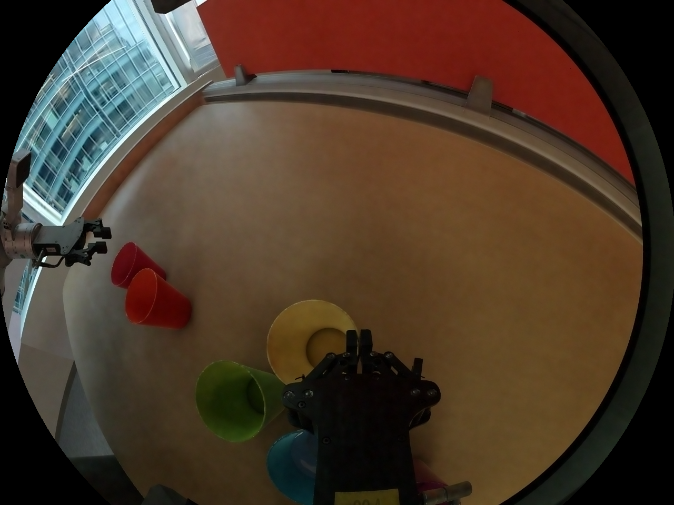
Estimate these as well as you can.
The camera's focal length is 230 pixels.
- How far off is the green plastic cup at (247, 402) from whoever took this picture? Roughly is fine.
- 22cm
- How far away does the red plastic cup at (150, 300) sit from the point where this was shot? Roughly is fine.
- 26cm
- Which is further into the scene, point (141, 330) or point (237, 497)?
- point (141, 330)
- From where the camera stands, is point (476, 231) or point (308, 316) closer?
- point (308, 316)
- Compute the depth of point (319, 297) in camera coordinates. Roughly is fine.
- 27cm
- Depth of point (203, 177) from the viewer? Roughly is fine.
- 43cm
